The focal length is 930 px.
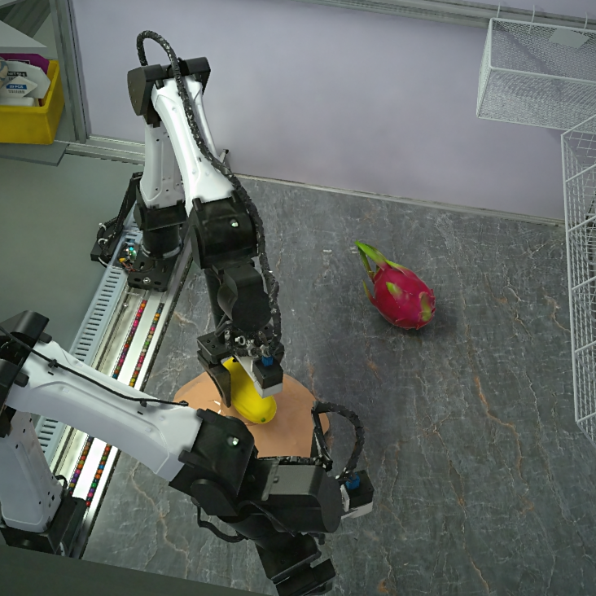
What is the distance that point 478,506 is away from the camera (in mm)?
1329

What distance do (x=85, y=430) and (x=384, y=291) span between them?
0.724 meters

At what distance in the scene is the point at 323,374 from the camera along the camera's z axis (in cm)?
148.1

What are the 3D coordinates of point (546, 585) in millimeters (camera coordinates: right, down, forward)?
(335, 387, 1250)

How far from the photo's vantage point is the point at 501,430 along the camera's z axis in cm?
142.5

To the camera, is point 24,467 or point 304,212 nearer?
point 24,467

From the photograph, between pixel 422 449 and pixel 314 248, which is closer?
pixel 422 449

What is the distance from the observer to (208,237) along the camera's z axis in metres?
1.184

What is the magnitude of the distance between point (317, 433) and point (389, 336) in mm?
601

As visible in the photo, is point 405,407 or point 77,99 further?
point 77,99

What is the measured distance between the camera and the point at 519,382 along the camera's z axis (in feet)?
4.897

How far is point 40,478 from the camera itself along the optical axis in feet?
3.425

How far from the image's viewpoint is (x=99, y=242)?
163.5cm

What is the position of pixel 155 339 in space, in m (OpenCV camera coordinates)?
(-0.232, 0.067, 1.515)

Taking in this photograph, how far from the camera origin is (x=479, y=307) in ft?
5.260

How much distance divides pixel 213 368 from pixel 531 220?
31.42 inches

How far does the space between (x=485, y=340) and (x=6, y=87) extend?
101.8cm

